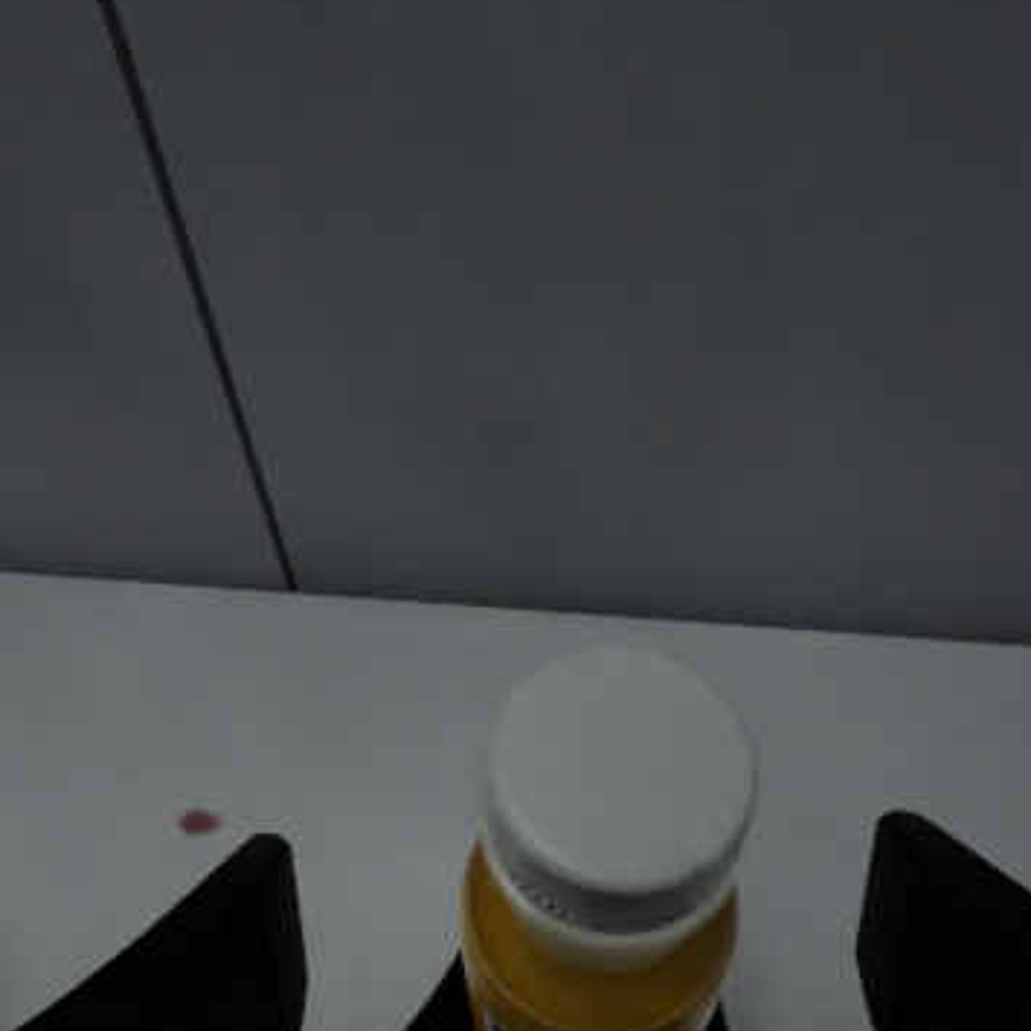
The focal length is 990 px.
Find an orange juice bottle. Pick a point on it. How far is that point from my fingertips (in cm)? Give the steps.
Where the fingertips would meet: pixel (580, 891), depth ≈ 11.8 cm
Orange juice bottle: pixel (544, 1017), depth ≈ 16.2 cm
Ahead = object depth - fingertip depth = 16.2 - 11.8 = 4.4 cm
Right of the fingertips ≈ -0.4 cm
Down from the fingertips ≈ 3.6 cm
Total distance = sqrt(ahead^2 + right^2 + down^2) = sqrt(4.4^2 + (-0.4)^2 + 3.6^2) = 5.7 cm
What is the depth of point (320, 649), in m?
0.41
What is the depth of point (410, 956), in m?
0.33
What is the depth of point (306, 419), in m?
0.35
